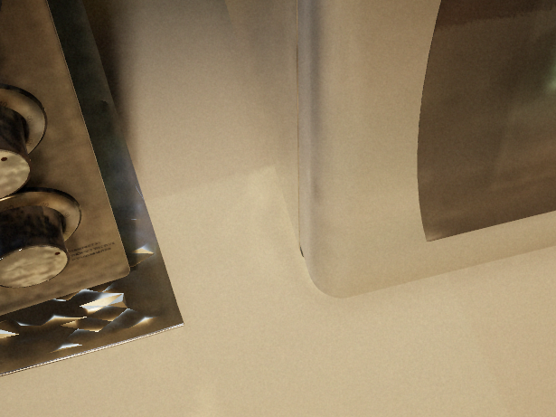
How far does the spot at (44, 251) lie from the point of view of this shot? Use a full sentence. Answer: Looking through the camera, the spot at (44, 251) is about 381 mm away.
Does the spot at (319, 347) or the spot at (531, 170) sit farther from the camera? Use a full sentence. Answer: Of the spot at (319, 347) and the spot at (531, 170), the one with the larger depth is the spot at (319, 347).
Please tell me the depth of the spot at (145, 232) as seen from the camera. Use a full sentence. Answer: In this image, the depth of the spot at (145, 232) is roughly 502 mm.
How far is the spot at (143, 416) from where the picture was taken? Use a full sentence. Answer: In camera coordinates, the spot at (143, 416) has a depth of 459 mm.
Where along the depth axis is the spot at (424, 241), counting from the camera? Use a full sentence. Answer: The estimated depth of the spot at (424, 241) from the camera is 421 mm.
